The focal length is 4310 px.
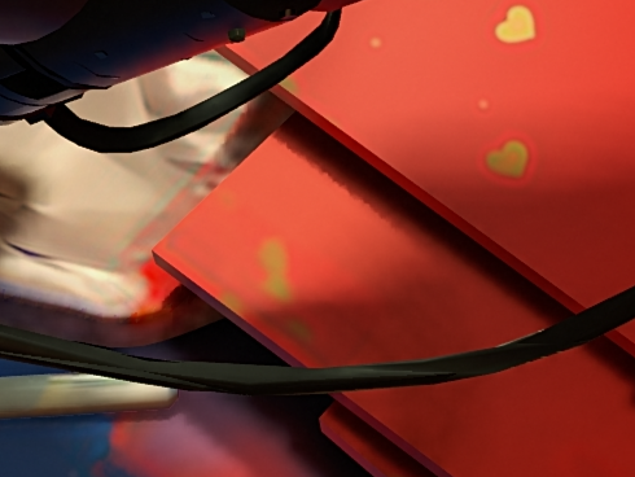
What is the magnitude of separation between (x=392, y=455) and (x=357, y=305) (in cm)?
3.4

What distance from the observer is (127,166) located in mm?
983

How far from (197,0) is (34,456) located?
7.48 inches

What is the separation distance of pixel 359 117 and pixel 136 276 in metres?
0.067

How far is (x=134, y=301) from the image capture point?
0.964 metres

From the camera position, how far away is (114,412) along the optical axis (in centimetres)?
97.8

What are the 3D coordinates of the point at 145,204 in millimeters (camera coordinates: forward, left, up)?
(977, 39, 8)

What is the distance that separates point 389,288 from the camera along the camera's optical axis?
940 mm

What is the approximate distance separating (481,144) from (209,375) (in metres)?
0.132

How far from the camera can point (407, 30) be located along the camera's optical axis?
3.099 ft

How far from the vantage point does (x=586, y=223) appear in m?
0.923

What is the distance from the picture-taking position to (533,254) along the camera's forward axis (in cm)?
92.1

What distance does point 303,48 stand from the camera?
0.898m

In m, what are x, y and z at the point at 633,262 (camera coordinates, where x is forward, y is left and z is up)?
(0.919, -0.067, -0.005)

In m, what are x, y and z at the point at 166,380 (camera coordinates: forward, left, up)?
(0.822, 0.029, -0.027)

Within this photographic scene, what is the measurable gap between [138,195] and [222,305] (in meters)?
0.047

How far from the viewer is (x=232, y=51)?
37.27 inches
